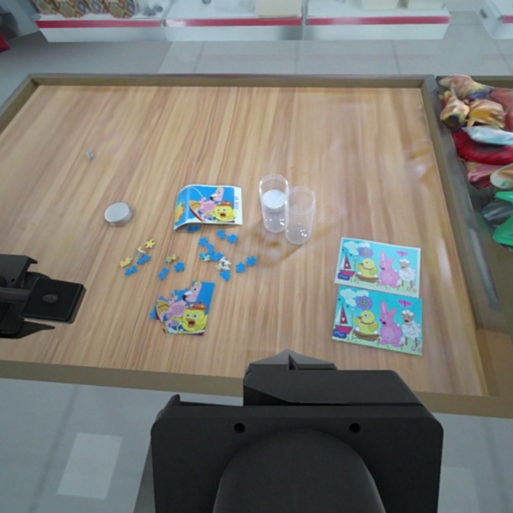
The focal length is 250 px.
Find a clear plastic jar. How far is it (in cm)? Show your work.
Location: (305, 200)
Edge pixels: (284, 215), (313, 215)
Apparent span = 313 − 284 = 29 px
Actual span ≈ 5.2 cm
Distance = focal length × actual span ÷ apparent span = 250 × 5.2 ÷ 29 = 44.8 cm
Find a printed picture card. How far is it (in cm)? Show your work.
Location: (393, 260)
Edge pixels: (338, 260), (419, 273)
Apparent span = √((419 − 338)² + (273 − 260)²) = 82 px
Actual span ≈ 15.7 cm
Distance = focal length × actual span ÷ apparent span = 250 × 15.7 ÷ 82 = 47.9 cm
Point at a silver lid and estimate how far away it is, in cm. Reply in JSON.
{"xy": [119, 216], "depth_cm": 56.1}
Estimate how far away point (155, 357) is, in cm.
43.9
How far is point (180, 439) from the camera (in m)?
0.088
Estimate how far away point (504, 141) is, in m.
0.566
